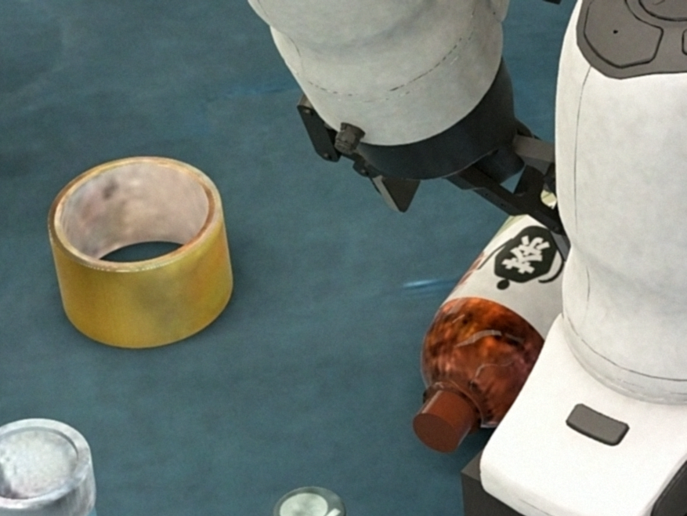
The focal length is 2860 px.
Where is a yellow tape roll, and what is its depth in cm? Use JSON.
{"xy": [178, 190], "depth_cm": 150.9}
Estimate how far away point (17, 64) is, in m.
1.668
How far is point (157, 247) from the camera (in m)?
1.537
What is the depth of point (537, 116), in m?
1.588
